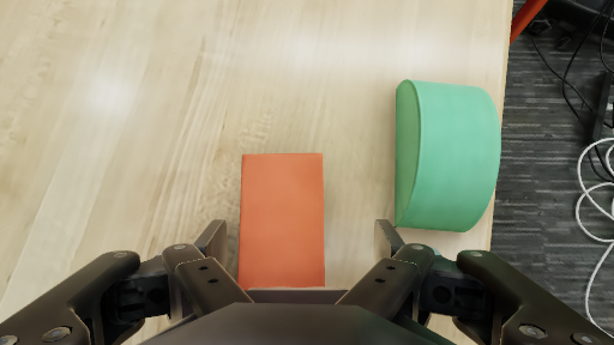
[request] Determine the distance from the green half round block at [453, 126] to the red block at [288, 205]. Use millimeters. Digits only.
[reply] 83
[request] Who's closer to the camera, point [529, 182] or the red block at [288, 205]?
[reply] red block at [288, 205]
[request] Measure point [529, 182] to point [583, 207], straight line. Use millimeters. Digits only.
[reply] 183
